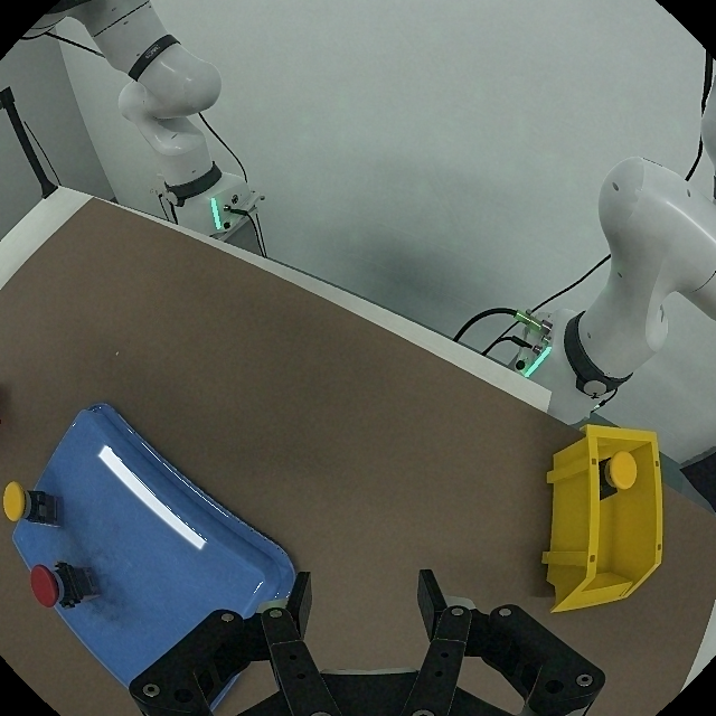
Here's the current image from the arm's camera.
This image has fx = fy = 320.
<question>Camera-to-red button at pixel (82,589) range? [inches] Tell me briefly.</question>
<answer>It's about 6.2 inches away.</answer>
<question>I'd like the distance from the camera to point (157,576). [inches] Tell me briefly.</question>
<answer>Around 7.9 inches.</answer>
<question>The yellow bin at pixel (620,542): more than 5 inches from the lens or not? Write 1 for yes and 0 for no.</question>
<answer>1</answer>
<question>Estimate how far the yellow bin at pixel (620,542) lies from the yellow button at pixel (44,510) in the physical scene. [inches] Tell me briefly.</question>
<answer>They're about 23.7 inches apart.</answer>
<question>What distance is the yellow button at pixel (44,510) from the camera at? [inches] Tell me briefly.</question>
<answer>It's 7.1 inches away.</answer>
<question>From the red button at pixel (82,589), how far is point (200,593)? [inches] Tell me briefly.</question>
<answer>The distance is about 4.9 inches.</answer>
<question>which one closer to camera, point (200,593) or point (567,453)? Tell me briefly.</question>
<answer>Should be point (200,593).</answer>
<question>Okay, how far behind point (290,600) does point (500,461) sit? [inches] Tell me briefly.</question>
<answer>My estimate is 7.6 inches.</answer>
